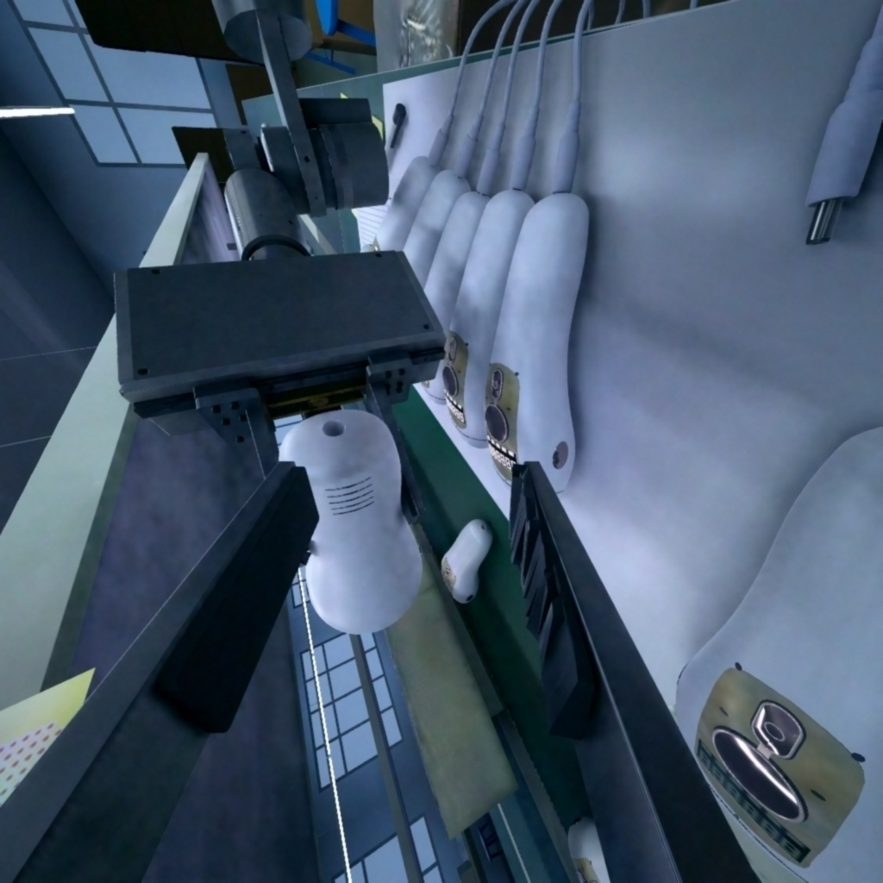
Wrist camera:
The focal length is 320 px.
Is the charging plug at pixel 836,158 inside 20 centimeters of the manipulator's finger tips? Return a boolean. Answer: true
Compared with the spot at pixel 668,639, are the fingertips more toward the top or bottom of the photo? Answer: top
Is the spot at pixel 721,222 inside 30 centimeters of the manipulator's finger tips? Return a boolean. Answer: true
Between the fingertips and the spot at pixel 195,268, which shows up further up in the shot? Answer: the spot at pixel 195,268
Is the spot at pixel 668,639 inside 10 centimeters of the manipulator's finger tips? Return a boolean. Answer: false
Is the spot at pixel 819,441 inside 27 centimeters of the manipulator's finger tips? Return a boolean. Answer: true
